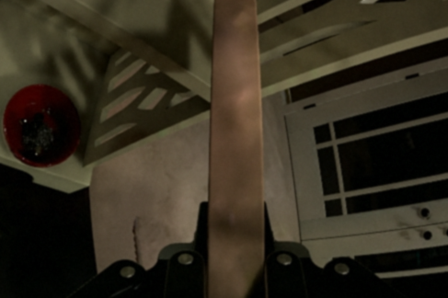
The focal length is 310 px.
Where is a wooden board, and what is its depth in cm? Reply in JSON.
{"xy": [243, 131], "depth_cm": 11.1}
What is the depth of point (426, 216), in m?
1.650
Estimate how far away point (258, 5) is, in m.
0.307
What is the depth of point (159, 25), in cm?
22.9
